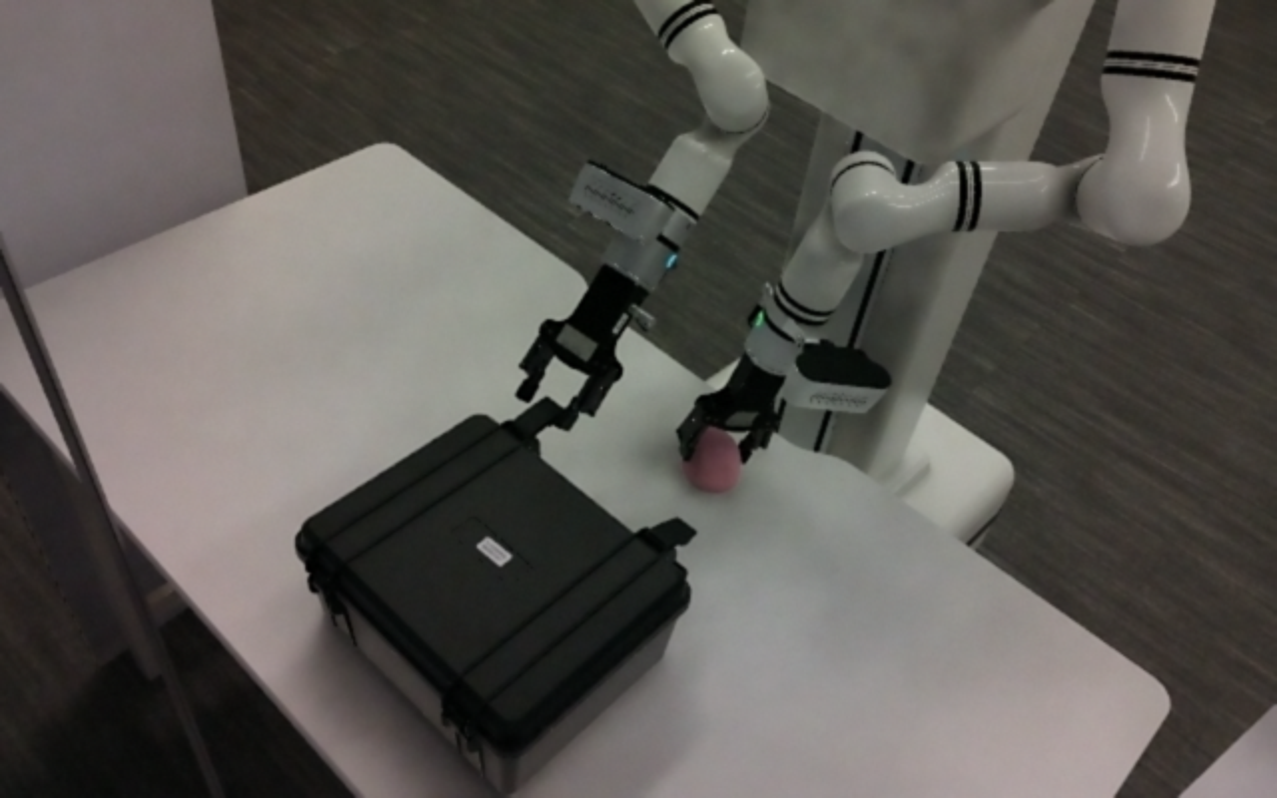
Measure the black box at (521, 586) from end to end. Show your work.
Real span ~ 27.8 cm
Opposite edges: (400, 461), (624, 692)
Span in pixels = sqrt((624 - 400)**2 + (692 - 461)**2) = 322 px
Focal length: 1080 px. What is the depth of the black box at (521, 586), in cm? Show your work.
Distance = focal length * real span / span in pixels = 1080 * 27.8 / 322 = 93.2 cm
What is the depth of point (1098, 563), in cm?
207.5
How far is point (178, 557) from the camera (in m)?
1.015
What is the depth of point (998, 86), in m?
1.052
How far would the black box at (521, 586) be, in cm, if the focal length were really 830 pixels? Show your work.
Distance = focal length * real span / span in pixels = 830 * 27.8 / 322 = 71.7 cm
